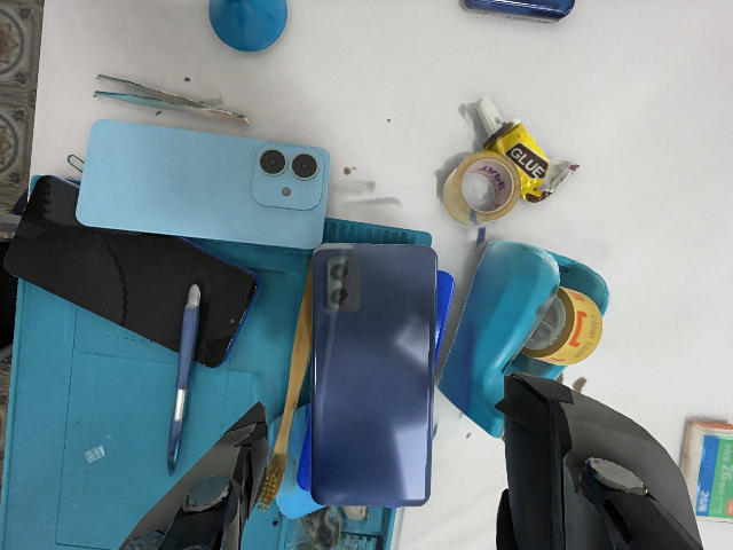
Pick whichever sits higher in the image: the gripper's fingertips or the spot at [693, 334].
The spot at [693, 334]
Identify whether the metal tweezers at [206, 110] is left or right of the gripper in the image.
Left
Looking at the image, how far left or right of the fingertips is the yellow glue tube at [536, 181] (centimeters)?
Right 11.3 cm
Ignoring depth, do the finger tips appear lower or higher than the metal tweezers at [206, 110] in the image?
Lower
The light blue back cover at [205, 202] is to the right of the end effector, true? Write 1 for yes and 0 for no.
0
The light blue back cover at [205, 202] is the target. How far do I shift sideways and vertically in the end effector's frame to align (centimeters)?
Left 11.8 cm; up 11.8 cm
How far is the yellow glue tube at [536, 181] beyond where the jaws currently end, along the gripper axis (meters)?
About 0.046 m
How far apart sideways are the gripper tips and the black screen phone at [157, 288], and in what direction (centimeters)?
Left 15.2 cm
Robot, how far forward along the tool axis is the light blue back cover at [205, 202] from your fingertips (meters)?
About 0.044 m
